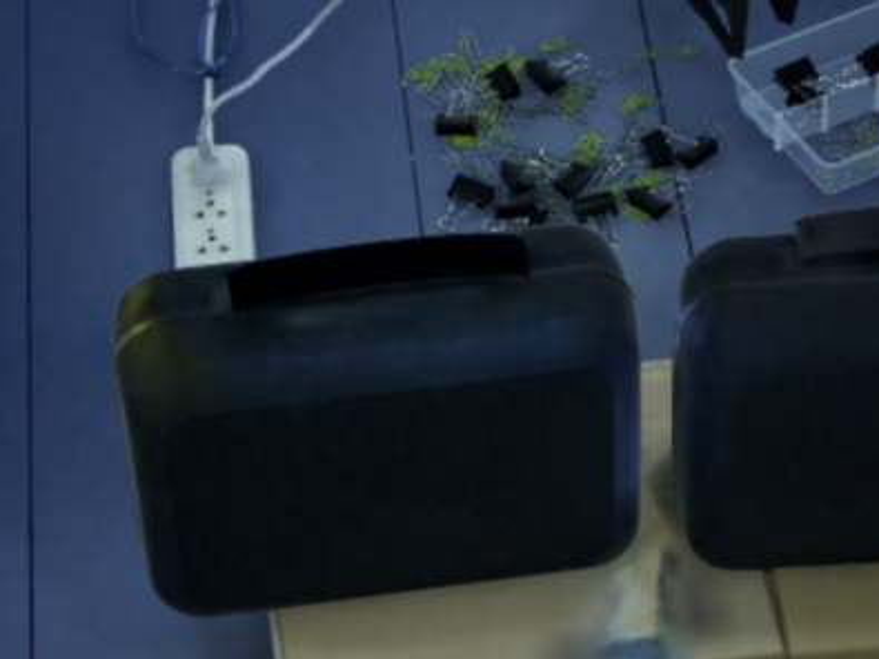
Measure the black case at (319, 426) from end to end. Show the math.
Real size ≈ 31.2 cm
Opposite edges: (124, 453), (640, 382)
Apparent size = √((640 − 124)² + (453 − 382)²) = 521 px
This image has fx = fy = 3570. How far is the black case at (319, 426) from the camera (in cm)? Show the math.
Depth = focal length × real size ÷ apparent size = 3570 × 31.2 ÷ 521 = 213.8 cm
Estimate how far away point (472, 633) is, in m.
2.217
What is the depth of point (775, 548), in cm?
222.8
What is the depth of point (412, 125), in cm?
281.3
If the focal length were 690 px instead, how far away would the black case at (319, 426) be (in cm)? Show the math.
Depth = focal length × real size ÷ apparent size = 690 × 31.2 ÷ 521 = 41.3 cm
